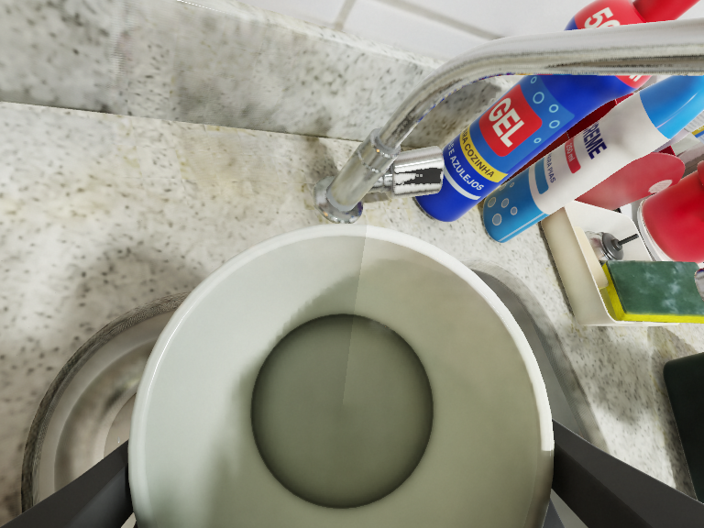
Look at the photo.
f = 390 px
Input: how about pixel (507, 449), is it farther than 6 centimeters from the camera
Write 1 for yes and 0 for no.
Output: 1
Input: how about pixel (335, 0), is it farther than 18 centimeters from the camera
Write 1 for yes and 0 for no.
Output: 1
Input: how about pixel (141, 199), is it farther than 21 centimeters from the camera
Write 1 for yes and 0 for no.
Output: 1
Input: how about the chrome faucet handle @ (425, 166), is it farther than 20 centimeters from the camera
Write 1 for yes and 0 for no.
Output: 1
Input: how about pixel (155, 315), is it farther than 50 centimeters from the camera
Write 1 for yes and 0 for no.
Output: 0
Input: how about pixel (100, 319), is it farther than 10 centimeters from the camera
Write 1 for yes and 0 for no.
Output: 1
